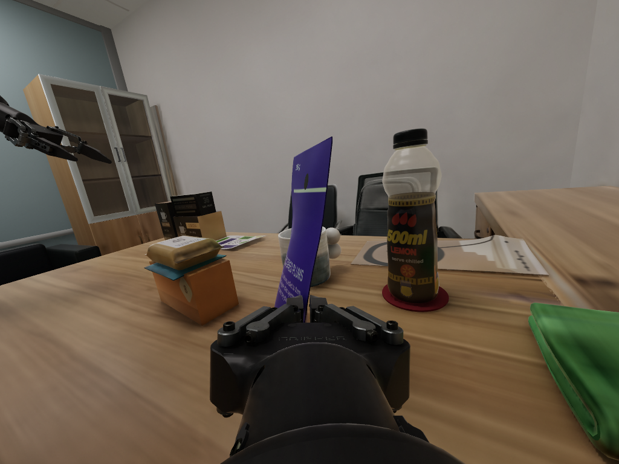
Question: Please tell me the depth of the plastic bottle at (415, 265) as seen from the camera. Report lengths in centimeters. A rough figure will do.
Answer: About 31 centimetres

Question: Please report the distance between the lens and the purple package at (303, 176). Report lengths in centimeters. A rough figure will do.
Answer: About 25 centimetres

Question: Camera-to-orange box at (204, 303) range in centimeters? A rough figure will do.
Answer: About 35 centimetres

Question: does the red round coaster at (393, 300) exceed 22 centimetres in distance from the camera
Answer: Yep

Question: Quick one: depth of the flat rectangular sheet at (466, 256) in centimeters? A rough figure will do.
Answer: About 46 centimetres

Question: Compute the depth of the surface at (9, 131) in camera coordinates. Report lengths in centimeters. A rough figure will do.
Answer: About 40 centimetres

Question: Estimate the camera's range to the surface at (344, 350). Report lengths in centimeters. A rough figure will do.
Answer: About 8 centimetres

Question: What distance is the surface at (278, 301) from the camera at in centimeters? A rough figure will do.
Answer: About 27 centimetres

